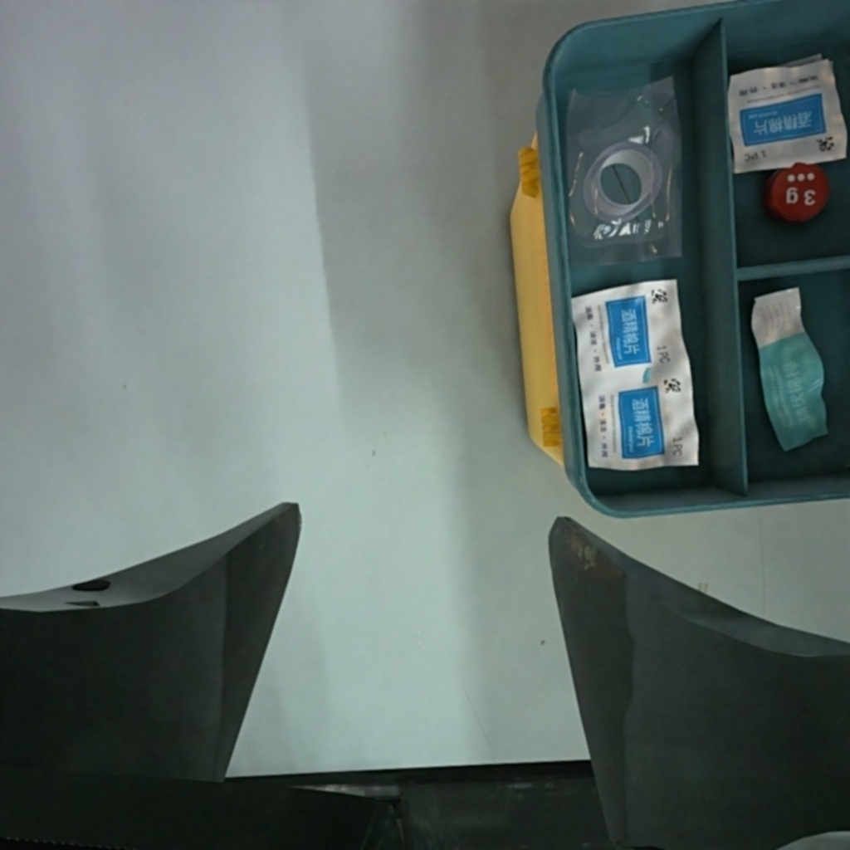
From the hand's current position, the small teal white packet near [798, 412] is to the right.
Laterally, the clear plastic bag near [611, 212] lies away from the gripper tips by 3.1 inches right.
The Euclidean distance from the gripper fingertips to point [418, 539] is 10.8 inches.
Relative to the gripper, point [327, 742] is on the left.
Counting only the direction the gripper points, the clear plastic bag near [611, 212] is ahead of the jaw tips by 5.5 inches.
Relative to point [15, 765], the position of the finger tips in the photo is higher.
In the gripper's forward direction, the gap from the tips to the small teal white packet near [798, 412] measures 3.5 inches.
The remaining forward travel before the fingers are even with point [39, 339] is 9.5 inches.
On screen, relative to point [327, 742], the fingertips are higher.
